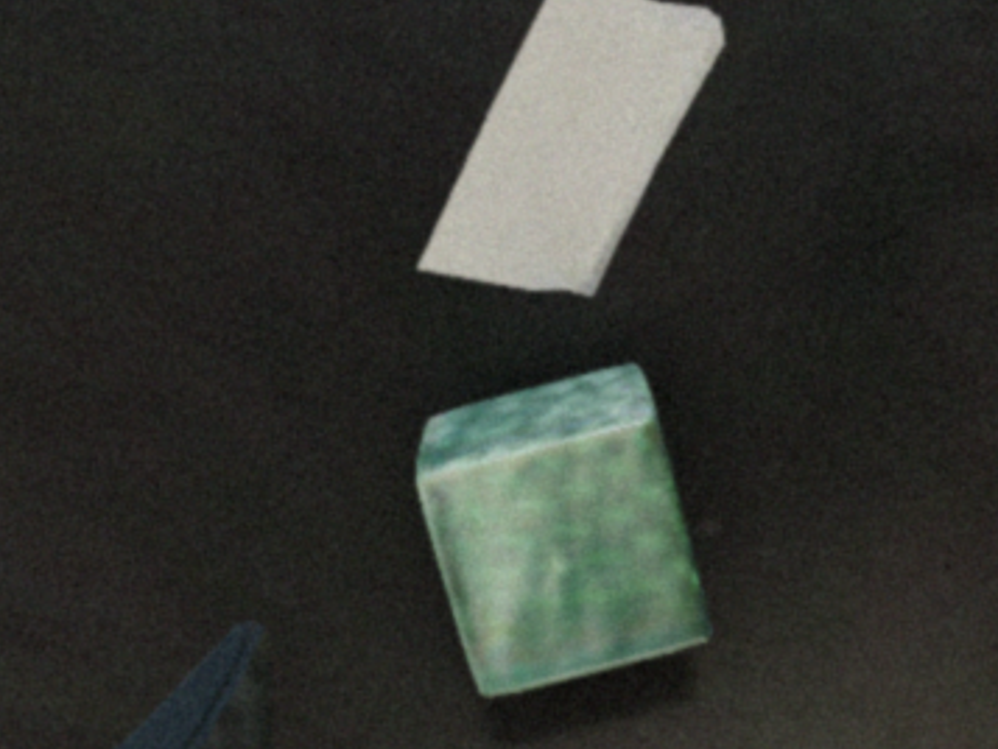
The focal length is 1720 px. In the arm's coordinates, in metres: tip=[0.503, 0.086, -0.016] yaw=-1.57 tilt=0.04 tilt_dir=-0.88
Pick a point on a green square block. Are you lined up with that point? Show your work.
Green square block: at (538, 529)
Where the gripper would land: (619, 575)
Error right in the picture: about -0.009 m
Error up in the picture: about 0.006 m
Picture right, in the arm's axes = (cos(yaw), sin(yaw)) = (cos(-1.57), sin(-1.57)) = (0.001, -1.000)
Picture up, in the arm's axes = (-sin(yaw), cos(yaw)) = (1.000, 0.001)
Move = error right * picture right + error up * picture up = -0.009 * (0.001, -1.000) + 0.006 * (1.000, 0.001) = (0.006, 0.009) m
Target = tip + move = (0.503, 0.086) + (0.006, 0.009) = (0.509, 0.095) m
Length of the move = sqrt(0.006^2 + 0.009^2) = 0.011 m
Lined up (within 0.02 m)? 0.011 < 0.02, so yes
